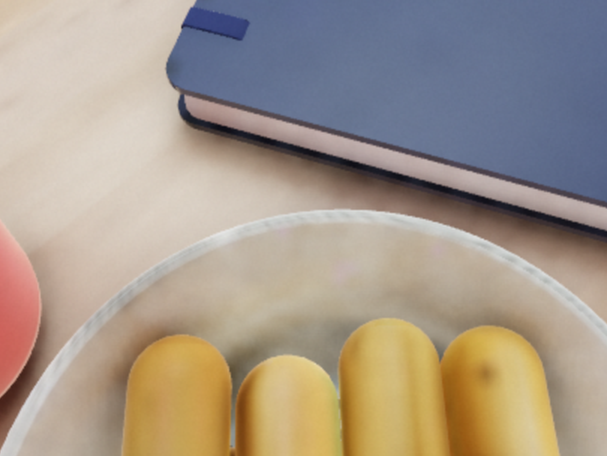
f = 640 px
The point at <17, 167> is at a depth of 0.180 m.
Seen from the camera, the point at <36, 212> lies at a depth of 0.175 m.
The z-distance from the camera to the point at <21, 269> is 0.147 m.
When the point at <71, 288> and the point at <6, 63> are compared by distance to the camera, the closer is the point at <71, 288>.
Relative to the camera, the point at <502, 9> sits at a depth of 0.169 m.
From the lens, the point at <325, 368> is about 0.147 m away.
